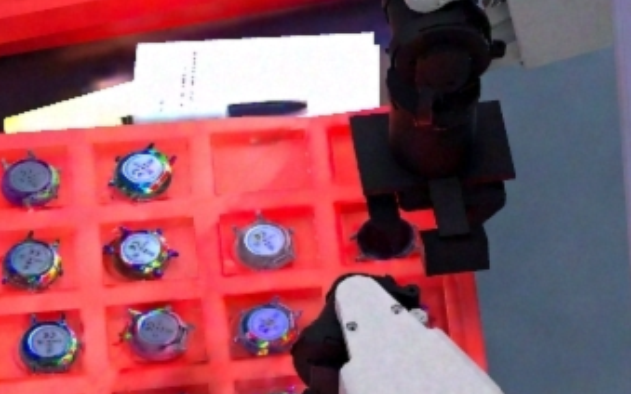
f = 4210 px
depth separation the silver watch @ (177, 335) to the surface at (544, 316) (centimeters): 110
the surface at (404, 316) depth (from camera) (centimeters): 251
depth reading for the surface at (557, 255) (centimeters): 408
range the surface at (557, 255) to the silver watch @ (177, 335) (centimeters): 119
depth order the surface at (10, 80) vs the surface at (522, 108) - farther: surface at (522, 108)
